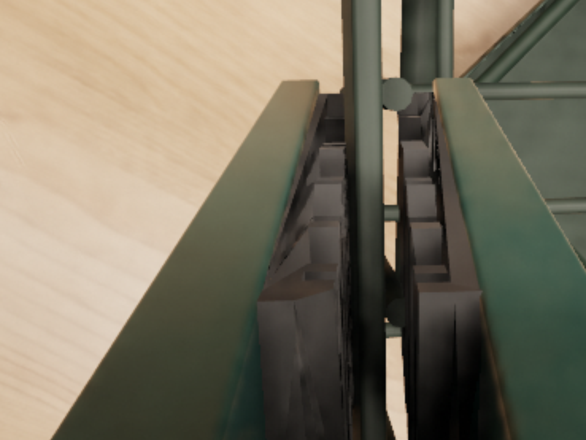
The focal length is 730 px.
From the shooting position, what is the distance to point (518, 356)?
0.110ft

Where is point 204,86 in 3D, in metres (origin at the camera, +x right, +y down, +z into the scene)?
(-0.027, -0.042, 0.240)

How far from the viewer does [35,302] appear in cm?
25.2

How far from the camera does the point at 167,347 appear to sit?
1.46 inches

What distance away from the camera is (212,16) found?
0.775 ft

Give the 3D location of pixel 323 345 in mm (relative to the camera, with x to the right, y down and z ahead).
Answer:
(2, 7, 43)

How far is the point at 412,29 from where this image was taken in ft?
0.402

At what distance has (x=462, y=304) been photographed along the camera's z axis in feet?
0.129

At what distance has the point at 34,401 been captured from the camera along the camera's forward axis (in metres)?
0.259

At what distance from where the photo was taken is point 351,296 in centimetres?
6.6

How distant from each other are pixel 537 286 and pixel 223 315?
0.017m

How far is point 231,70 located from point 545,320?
0.212 meters

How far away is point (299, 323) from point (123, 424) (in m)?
0.012

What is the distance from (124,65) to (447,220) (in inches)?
8.08

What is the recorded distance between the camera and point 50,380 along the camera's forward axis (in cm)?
25.7

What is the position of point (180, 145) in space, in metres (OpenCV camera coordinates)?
(-0.035, -0.023, 0.243)
